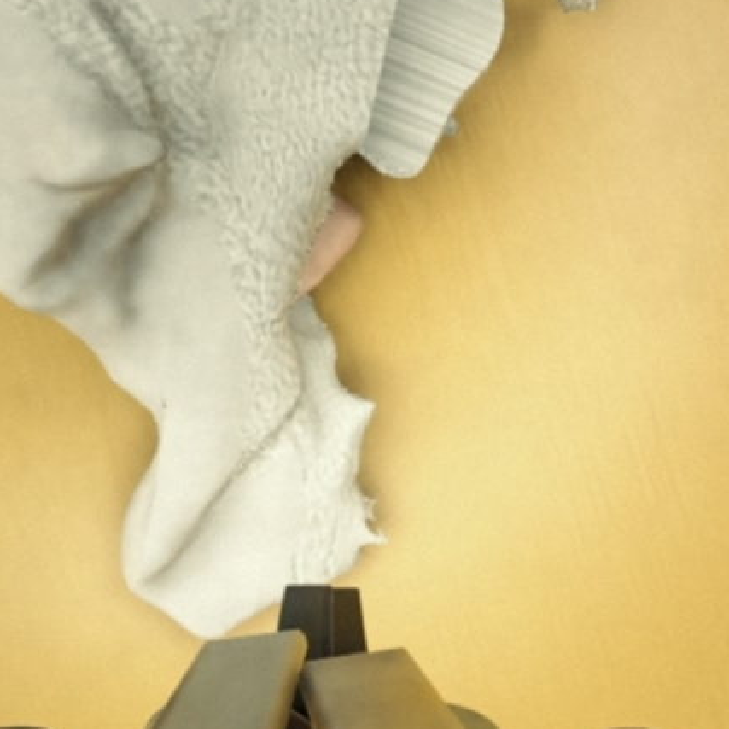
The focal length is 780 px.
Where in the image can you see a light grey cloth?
(151, 17)

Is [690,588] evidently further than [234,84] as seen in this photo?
Yes

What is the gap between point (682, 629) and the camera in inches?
12.52

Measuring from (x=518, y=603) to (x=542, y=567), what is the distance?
0.057 ft

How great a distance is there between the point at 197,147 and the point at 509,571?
0.666 feet

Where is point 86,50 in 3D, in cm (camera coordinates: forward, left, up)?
(18.5, 6.7, 7.6)

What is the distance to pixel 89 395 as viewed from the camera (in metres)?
0.300

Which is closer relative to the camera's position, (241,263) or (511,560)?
(241,263)

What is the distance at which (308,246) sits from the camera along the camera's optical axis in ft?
0.798

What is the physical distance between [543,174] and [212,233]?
14.3cm

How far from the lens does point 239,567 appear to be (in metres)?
0.284

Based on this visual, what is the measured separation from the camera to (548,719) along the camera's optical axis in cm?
31.8

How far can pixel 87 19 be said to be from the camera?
0.603 feet

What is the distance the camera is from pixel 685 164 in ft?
0.999

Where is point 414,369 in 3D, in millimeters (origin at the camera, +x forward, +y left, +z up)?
(305, -19, -2)

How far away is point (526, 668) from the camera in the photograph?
316mm

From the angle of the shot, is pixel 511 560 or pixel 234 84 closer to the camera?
pixel 234 84

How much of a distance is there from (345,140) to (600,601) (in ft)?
0.681
